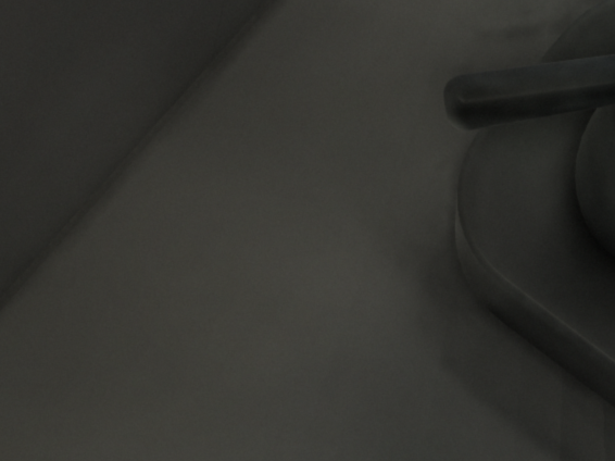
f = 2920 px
[request] distance from camera to the spot at (215, 288), in centimetres? Roughly is fine. Answer in a sentence.
[reply] The spot at (215, 288) lies at roughly 45 cm from the camera.
[request] dist the spot at (283, 62) to the spot at (468, 382), in centimetres? Roughly is fine. Answer in a sentence.
[reply] In the real scene, the spot at (283, 62) and the spot at (468, 382) are separated by 6 cm, point to point.
[request] how far apart the spot at (236, 340) and the spot at (255, 37)
(in centimetres) Roughly is fine. Answer in a sentence.
[reply] Measured point to point, the spot at (236, 340) and the spot at (255, 37) are 5 cm apart.
[request] the depth at the spot at (236, 340), in centimetres? Roughly is fine. Answer in a sentence.
[reply] The distance between the lens and the spot at (236, 340) is 45 cm.
[request] So how far is the spot at (42, 290) from the spot at (7, 57), in centimetres? Roughly is fine. Answer in a sentence.
[reply] The segment joining the spot at (42, 290) and the spot at (7, 57) has a length of 6 cm.
[request] distance camera the spot at (283, 62)
(in centimetres) Roughly is fine. Answer in a sentence.
[reply] Along the camera's viewing axis, the spot at (283, 62) is 46 cm out.
[request] Who is nearer to the camera, the spot at (7, 57) or the spot at (255, 37)? Answer in a sentence.
[reply] In the comparison between the spot at (7, 57) and the spot at (255, 37), the closer to the camera is the spot at (7, 57).
